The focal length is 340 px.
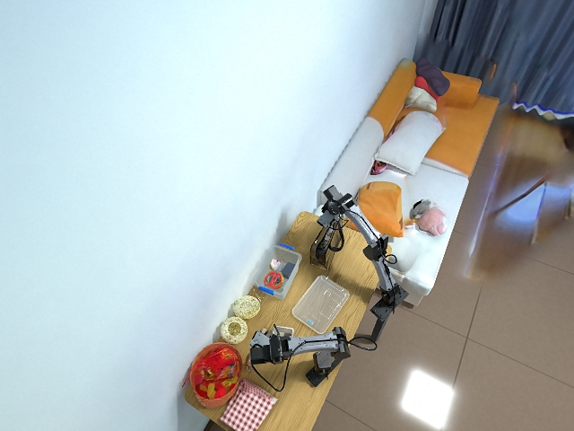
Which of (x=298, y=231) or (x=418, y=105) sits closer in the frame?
(x=298, y=231)

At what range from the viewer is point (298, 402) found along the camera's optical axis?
1.547m

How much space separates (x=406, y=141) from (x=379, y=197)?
663 millimetres

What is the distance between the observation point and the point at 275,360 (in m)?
1.190

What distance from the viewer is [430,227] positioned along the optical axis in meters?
2.245

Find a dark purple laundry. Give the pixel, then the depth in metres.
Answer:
(435, 84), 2.822 metres

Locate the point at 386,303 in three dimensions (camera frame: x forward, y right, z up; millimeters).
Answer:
(1725, 500, -446)

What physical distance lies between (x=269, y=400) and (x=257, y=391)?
0.063 meters

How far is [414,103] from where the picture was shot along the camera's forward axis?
2947 mm

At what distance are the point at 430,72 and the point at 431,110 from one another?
317mm

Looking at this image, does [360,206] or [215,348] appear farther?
[360,206]

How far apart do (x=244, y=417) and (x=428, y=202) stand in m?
1.746

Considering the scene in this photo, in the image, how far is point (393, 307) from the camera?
1.724 m

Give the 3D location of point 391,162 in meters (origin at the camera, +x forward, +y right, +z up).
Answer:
(2.553, 0.780, 0.398)

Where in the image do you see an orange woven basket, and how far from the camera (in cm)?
(204,401), 152.0 cm

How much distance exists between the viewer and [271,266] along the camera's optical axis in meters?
1.866

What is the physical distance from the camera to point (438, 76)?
112.16 inches

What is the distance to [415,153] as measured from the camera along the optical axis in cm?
259.6

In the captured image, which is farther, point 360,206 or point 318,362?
point 360,206

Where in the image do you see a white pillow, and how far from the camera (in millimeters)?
[421, 127], 2710 millimeters
